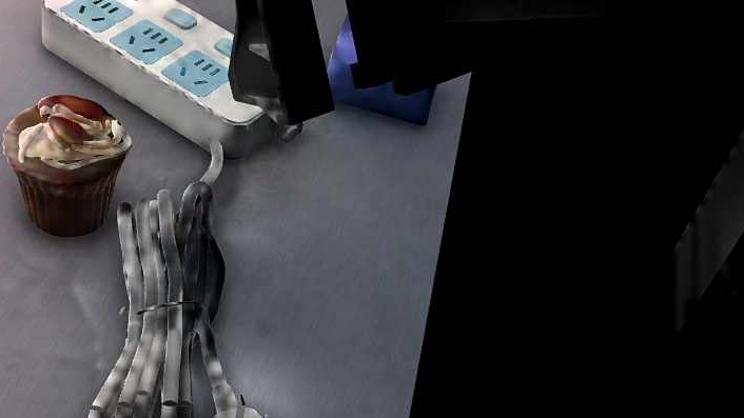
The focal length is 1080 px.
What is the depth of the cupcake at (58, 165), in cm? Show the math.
Physical size ≈ 7.6 cm
Edge pixels: (37, 228), (81, 98)
Size in the image = √((81 − 37)² + (228 − 98)²) = 137 px
Depth = focal length × physical size ÷ size in the image = 1080 × 7.6 ÷ 137 = 59.9 cm
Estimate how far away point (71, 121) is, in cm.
56.4
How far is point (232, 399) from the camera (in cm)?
53.1
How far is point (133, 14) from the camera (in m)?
0.690
